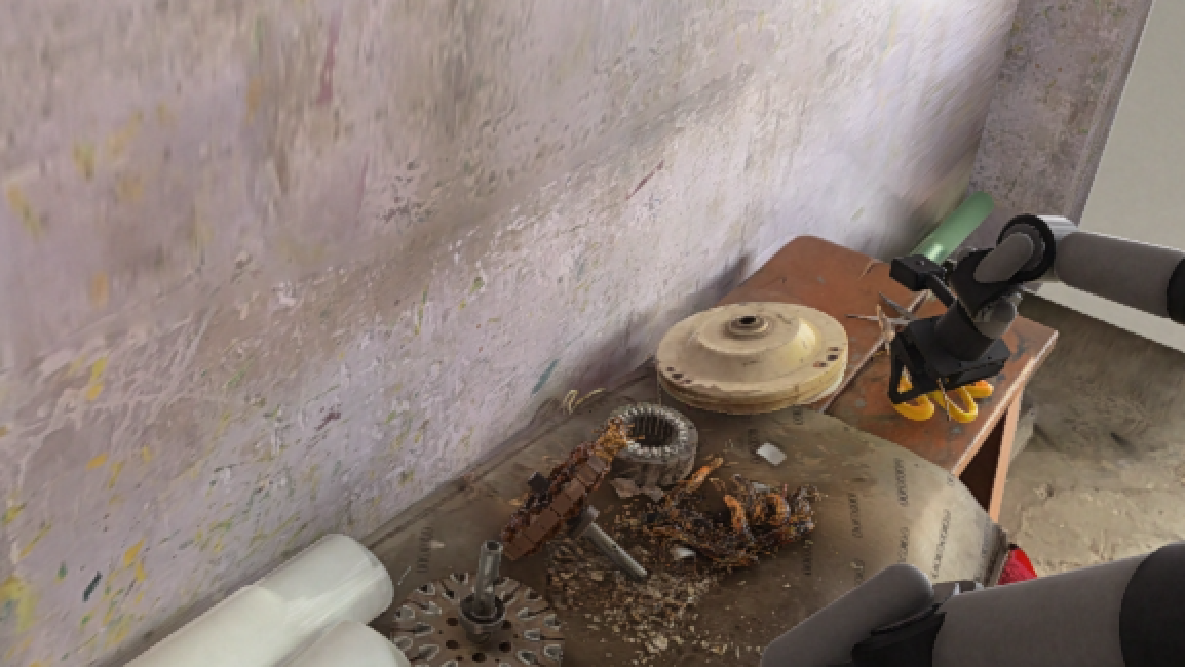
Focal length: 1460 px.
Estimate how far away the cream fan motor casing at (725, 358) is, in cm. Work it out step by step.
True size ≈ 20.0 cm
Edges: (655, 358), (848, 358)
Apparent size = 848 - 655 = 193 px
Distance from the camera = focal length * true size / apparent size = 1460 * 20.0 / 193 = 151.3 cm
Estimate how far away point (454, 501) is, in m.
1.347
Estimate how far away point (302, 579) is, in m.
1.132
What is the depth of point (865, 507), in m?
1.406
